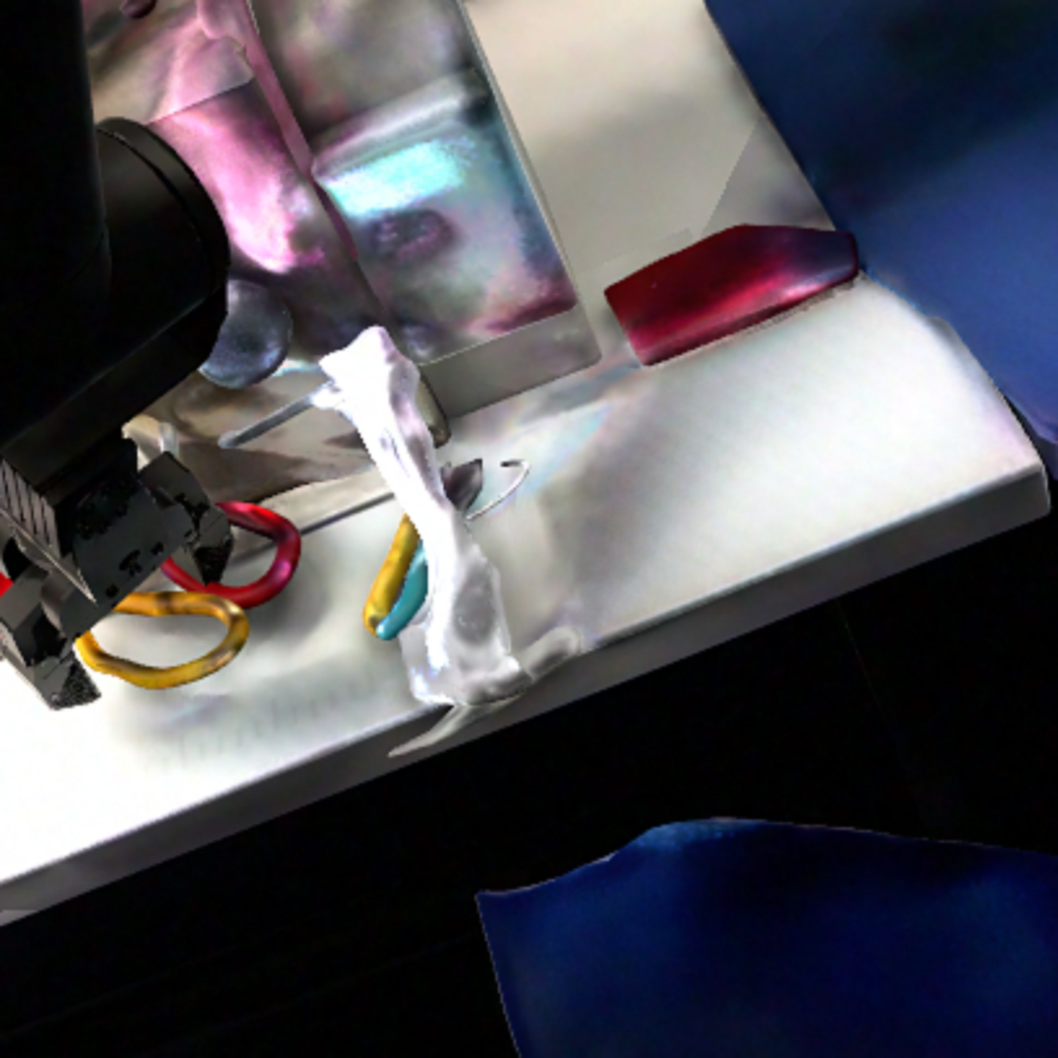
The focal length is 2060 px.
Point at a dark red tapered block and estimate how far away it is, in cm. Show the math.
Pixel: (665, 299)
Edges: (623, 331), (838, 231)
Apparent span = √((838 - 623)² + (331 - 231)²) = 237 px
Physical span ≈ 12.2 cm
Distance from the camera = focal length × physical span / apparent span = 2060 × 12.2 / 237 = 106.0 cm
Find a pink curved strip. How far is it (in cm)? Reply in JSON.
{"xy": [229, 19], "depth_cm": 94.3}
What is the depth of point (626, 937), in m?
0.990
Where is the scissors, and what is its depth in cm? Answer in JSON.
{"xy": [263, 522], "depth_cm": 104.8}
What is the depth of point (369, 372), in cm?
101.0
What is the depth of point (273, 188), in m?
0.955
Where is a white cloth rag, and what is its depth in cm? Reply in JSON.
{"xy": [442, 639], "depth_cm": 95.9}
